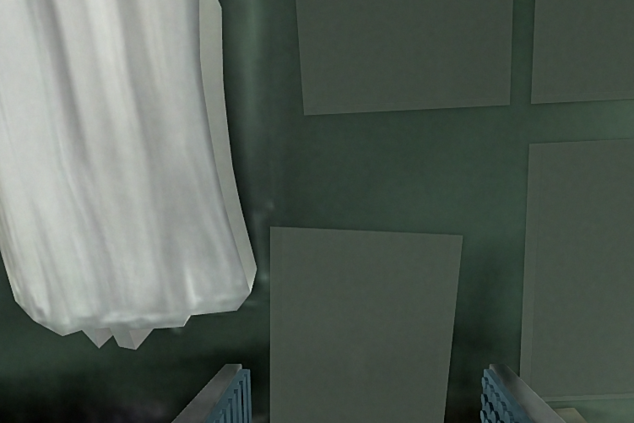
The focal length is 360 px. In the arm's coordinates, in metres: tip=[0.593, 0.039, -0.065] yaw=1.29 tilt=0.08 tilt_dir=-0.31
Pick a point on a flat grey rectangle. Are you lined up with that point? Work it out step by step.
Flat grey rectangle: pixel (356, 318)
Where the gripper would land: (364, 368)
Error right in the image ≈ -0.002 m
Error up in the image ≈ 0.019 m
Image right, in the arm's axes = (cos(yaw), sin(yaw)) = (cos(1.29), sin(1.29)) = (0.277, 0.961)
Image up, in the arm's axes = (-sin(yaw), cos(yaw)) = (-0.961, 0.277)
Move = error right × image right + error up × image up = -0.002 × (0.277, 0.961) + 0.019 × (-0.961, 0.277) = (-0.019, 0.003) m
Goal = tip + move = (0.593, 0.039) + (-0.019, 0.003) = (0.574, 0.042) m
Length of the move = √((-0.019)² + 0.003²) = 0.019 m
Lined up (within 0.02 m)? 0.019 < 0.02, so yes
